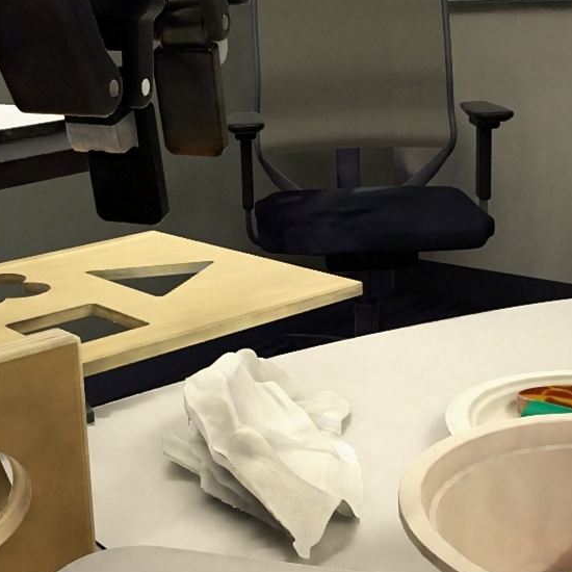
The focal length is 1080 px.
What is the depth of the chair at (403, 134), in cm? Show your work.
Real span ≈ 58.5 cm
Edges: (241, 164), (513, 114)
Span in pixels = √((513 - 241)² + (164 - 114)²) = 277 px
Distance = focal length × real span / span in pixels = 1080 × 58.5 / 277 = 228.1 cm
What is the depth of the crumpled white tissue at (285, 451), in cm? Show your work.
Real span ≈ 9.9 cm
Edges: (184, 382), (362, 504)
Span in pixels = √((362 - 184)² + (504 - 382)²) = 216 px
Distance = focal length × real span / span in pixels = 1080 × 9.9 / 216 = 49.5 cm
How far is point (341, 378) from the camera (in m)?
0.651
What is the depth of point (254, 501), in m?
0.473
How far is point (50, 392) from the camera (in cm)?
29.5
